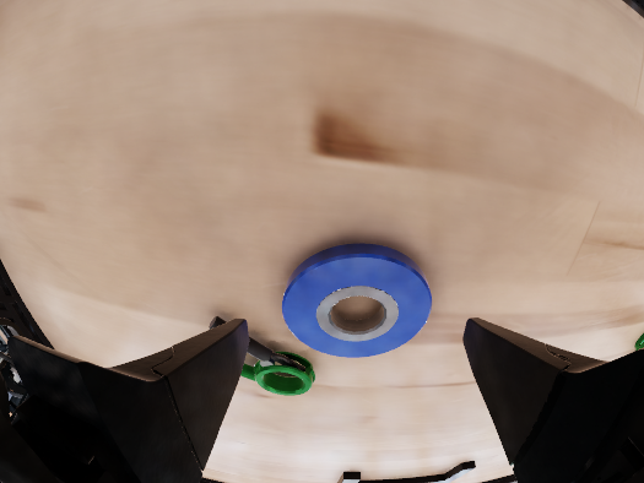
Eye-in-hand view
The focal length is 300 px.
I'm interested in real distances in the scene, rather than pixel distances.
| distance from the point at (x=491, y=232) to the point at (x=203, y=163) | 11.4 centimetres |
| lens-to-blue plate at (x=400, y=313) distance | 12.2 centimetres |
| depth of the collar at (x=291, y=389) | 16.1 centimetres |
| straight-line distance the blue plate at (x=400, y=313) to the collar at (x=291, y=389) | 8.5 centimetres |
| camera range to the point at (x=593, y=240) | 10.8 centimetres |
